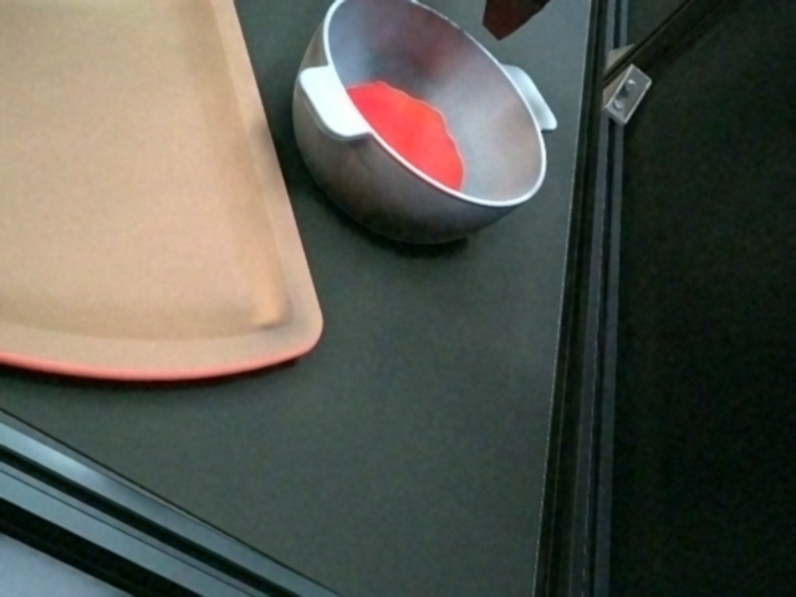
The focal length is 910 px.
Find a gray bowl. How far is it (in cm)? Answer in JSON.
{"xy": [366, 47], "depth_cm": 44.4}
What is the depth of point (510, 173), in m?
0.44
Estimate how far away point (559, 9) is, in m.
0.66
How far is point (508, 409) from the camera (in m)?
0.40
